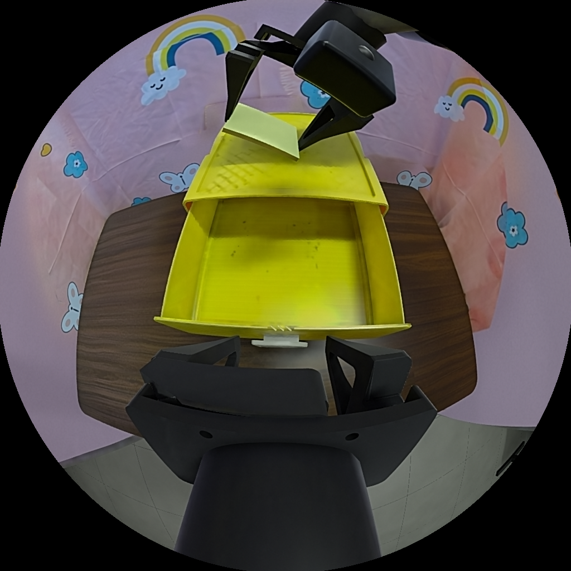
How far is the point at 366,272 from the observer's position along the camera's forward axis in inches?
7.82

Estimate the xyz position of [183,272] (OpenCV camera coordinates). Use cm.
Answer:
(-9.2, -1.1, 16.2)

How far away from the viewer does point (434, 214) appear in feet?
1.417

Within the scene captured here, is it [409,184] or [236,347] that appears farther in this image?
[409,184]

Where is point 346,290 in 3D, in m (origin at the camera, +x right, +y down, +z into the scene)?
(0.062, 0.005, 0.195)

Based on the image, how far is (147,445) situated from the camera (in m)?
0.753

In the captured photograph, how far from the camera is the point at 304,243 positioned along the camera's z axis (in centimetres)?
21.4

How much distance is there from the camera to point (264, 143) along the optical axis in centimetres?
14.6

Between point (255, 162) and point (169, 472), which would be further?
point (169, 472)

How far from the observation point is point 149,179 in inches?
15.13

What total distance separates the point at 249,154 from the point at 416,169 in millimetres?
514

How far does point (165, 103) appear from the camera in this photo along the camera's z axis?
8.70 inches

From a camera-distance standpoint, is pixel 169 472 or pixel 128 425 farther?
pixel 169 472

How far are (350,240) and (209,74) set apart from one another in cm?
39.6

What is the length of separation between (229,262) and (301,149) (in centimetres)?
14.2

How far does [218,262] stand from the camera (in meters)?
0.205

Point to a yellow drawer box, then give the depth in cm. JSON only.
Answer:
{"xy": [246, 243], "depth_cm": 21.3}

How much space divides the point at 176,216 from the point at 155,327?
270 millimetres
